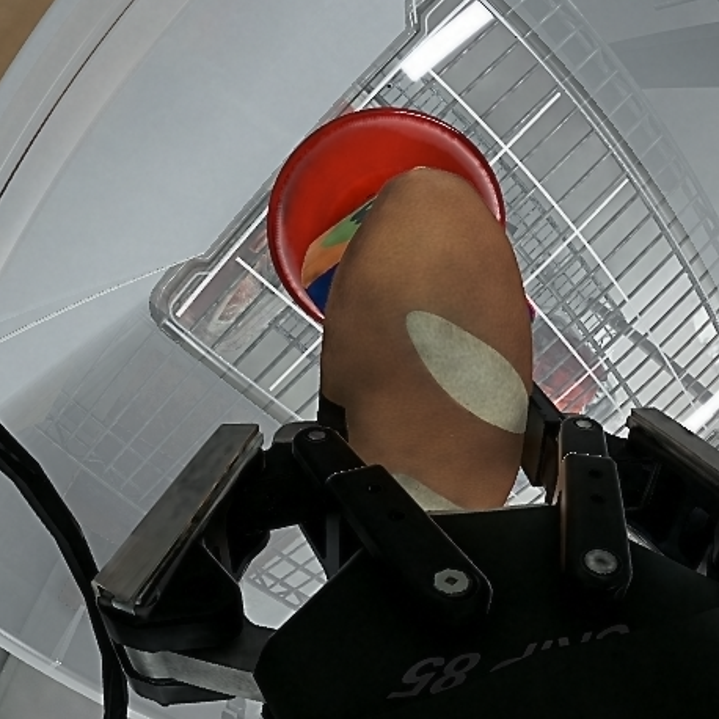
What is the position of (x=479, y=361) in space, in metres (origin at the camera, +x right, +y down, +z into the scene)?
(0.031, 0.001, 0.132)

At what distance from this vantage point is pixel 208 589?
0.077 m

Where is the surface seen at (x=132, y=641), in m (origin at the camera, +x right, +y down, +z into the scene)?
(-0.035, 0.045, 0.068)

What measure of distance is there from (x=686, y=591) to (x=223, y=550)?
3.52 inches

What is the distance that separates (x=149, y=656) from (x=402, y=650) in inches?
1.63

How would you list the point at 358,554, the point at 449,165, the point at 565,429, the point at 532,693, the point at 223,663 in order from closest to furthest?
the point at 532,693
the point at 223,663
the point at 358,554
the point at 565,429
the point at 449,165

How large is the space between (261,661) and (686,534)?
102 millimetres

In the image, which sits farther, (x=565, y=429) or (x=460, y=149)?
(x=460, y=149)

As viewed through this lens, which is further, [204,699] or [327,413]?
[327,413]

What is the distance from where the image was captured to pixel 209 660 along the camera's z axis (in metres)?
0.071

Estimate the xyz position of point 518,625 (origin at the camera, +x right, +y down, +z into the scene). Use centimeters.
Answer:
(2.5, 4.1, 7.1)

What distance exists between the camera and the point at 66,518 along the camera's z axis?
7.8 centimetres

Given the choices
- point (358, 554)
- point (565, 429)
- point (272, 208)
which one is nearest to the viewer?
point (358, 554)

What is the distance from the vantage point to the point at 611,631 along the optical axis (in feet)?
0.221

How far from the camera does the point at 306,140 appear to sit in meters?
0.305

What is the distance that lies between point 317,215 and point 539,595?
243 millimetres

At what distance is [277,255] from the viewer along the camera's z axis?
33.4 centimetres

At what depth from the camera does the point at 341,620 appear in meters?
0.073

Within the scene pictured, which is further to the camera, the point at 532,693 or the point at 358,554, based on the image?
the point at 358,554

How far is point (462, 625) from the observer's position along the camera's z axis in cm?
6.9

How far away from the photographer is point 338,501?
0.098 meters

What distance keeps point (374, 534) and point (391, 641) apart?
20 millimetres

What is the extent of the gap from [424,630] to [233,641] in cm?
3.1
